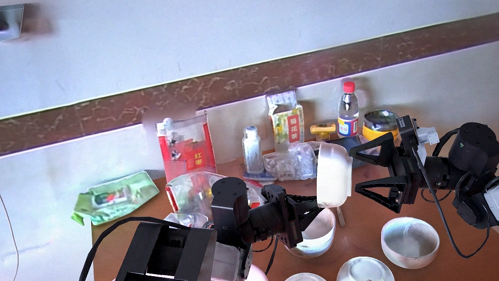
- Where along the depth axis is the green wet wipes pack, counting from the camera?
- about 4.0 ft
- open gripper how much for the white bowl at (333, 178)?
- about 0.2 ft
- Compute the norm of the vector from the small clear plastic bag at (288, 166) to the silvery-gray bottle at (256, 159).
- about 0.3 ft
- Need to know how long the white bowl at (333, 178) is before moving on.
- about 0.4 ft
- What is the distance between the camera and the silvery-gray bottle at (256, 159)?
- about 4.1 ft
- How wide is the bowl at (402, 235)?
- about 0.4 ft
- From this vantage point, how far off is the small clear plastic bag at (288, 166)?
- about 4.1 ft
